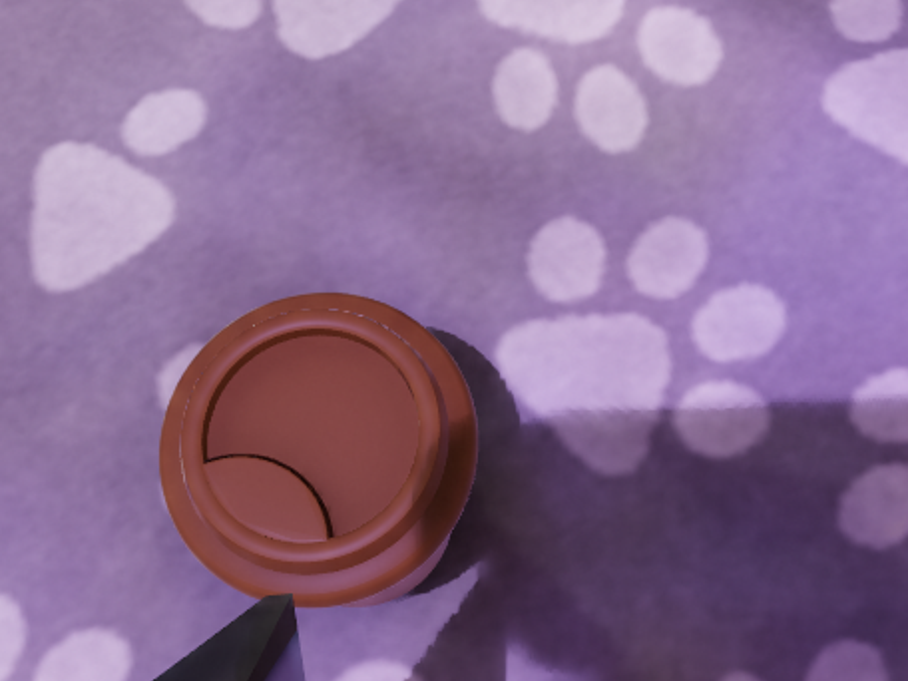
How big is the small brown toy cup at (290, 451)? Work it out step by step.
Physical span ≈ 3.3 cm
Edge pixels: (159, 451), (477, 451)
Span in the image = 477 - 159 = 318 px
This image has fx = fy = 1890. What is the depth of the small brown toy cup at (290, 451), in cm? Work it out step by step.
Depth = focal length · physical span / span in the image = 1890 · 3.3 / 318 = 19.6 cm
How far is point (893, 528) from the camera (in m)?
0.225
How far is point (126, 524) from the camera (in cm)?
23.1
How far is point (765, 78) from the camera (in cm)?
24.7
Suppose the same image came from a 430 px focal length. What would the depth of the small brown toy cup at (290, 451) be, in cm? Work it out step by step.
Depth = focal length · physical span / span in the image = 430 · 3.3 / 318 = 4.5 cm
